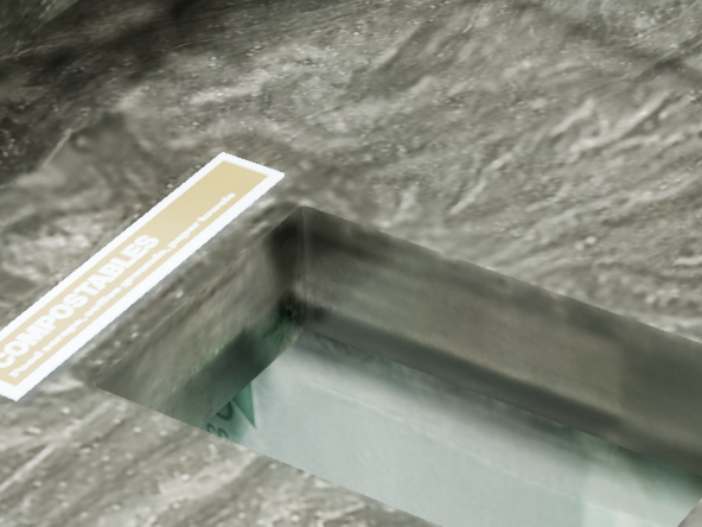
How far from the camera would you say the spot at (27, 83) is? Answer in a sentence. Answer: The camera is separated from the spot at (27, 83) by 1.27 metres.
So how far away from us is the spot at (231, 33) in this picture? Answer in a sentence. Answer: From where the picture was taken, the spot at (231, 33) is about 1.30 metres away.
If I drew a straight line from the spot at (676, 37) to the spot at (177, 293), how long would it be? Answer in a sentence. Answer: distance from the spot at (676, 37) to the spot at (177, 293) is roughly 0.29 metres
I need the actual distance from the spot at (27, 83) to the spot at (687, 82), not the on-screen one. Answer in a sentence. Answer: Measured in 3D, the distance from the spot at (27, 83) to the spot at (687, 82) is 0.30 metres.
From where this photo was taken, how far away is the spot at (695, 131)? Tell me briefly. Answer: The camera depth at the spot at (695, 131) is 1.22 metres.
